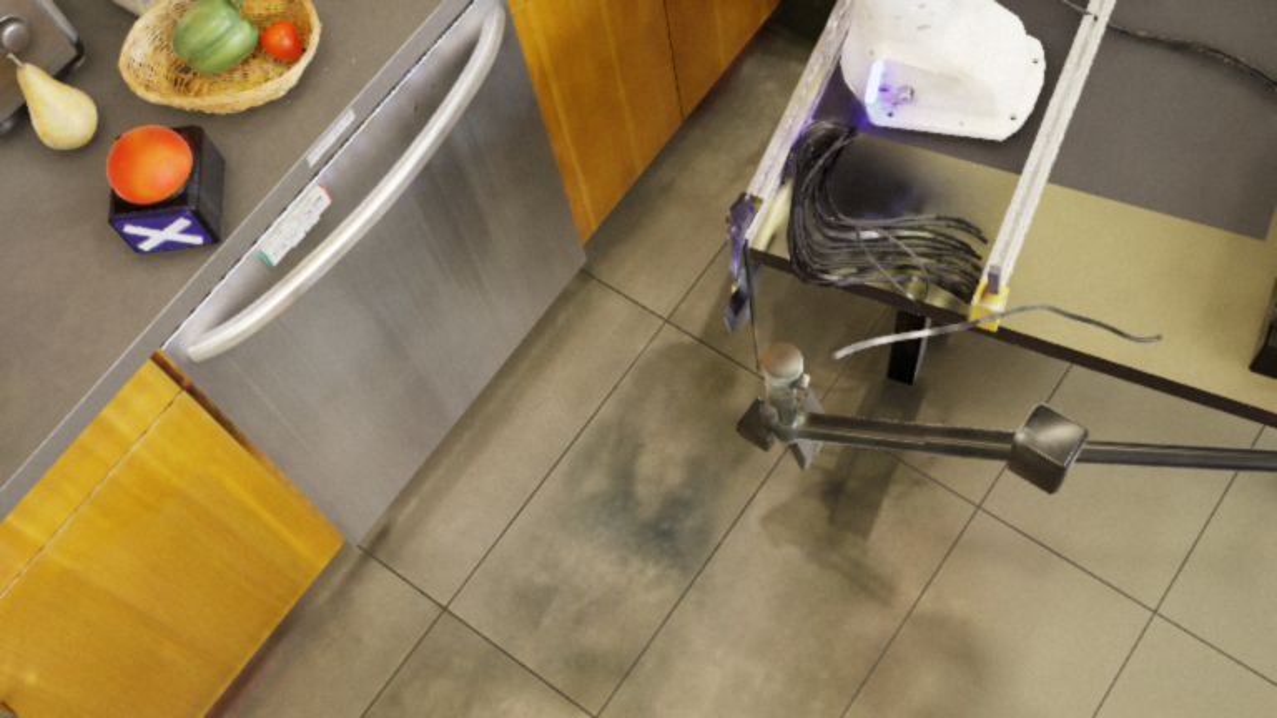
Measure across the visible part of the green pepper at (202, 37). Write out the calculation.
Physical size ≈ 9.0 cm
Edge pixels: (172, 37), (257, 37)
Apparent size = 257 − 172 = 85 px
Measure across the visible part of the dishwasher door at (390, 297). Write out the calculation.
Physical size ≈ 59.2 cm
Edge pixels: (254, 449), (545, 126)
Apparent size = √((545 − 254)² + (449 − 126)²) = 435 px
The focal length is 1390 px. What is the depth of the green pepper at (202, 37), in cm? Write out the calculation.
Distance from the camera = focal length × physical size ÷ apparent size = 1390 × 9.0 ÷ 85 = 147.2 cm
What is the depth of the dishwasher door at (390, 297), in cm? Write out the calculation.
Distance from the camera = focal length × physical size ÷ apparent size = 1390 × 59.2 ÷ 435 = 189.2 cm
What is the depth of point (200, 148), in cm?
145.5
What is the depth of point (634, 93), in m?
2.174
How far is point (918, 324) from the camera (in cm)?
205.2
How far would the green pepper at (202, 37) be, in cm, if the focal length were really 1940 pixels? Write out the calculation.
Distance from the camera = focal length × physical size ÷ apparent size = 1940 × 9.0 ÷ 85 = 205.4 cm
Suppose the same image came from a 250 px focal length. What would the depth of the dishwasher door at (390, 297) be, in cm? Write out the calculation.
Distance from the camera = focal length × physical size ÷ apparent size = 250 × 59.2 ÷ 435 = 34.0 cm
